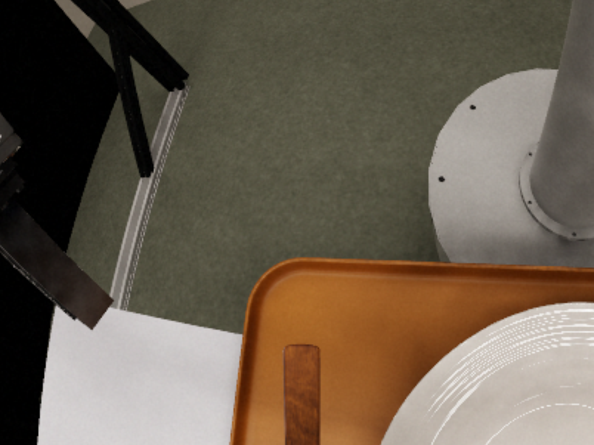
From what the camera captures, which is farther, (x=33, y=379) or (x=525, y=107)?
(x=33, y=379)

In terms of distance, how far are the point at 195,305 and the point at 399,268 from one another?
3.084ft

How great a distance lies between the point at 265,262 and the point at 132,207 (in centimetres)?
50.8

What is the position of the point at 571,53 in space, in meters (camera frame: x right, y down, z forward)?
(0.265, -0.172, 0.329)

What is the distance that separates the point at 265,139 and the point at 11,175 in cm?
104.8

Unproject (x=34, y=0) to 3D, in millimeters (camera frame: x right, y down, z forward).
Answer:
(-820, -713, 1020)

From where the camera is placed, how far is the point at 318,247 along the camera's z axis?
3.367ft

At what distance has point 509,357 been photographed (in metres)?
0.182

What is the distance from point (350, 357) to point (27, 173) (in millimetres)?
1303

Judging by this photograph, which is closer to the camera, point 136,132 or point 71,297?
point 71,297

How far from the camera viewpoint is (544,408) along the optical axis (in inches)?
7.27

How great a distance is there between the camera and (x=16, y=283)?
1135 mm

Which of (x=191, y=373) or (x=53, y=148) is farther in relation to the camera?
(x=53, y=148)

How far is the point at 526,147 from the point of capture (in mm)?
649

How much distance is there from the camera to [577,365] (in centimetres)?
17.4

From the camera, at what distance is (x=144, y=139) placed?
123.6 centimetres

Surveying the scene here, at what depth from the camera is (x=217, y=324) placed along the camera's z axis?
105.5 cm

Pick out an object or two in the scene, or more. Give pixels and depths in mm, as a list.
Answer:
- steak knife (308,408): 159 mm
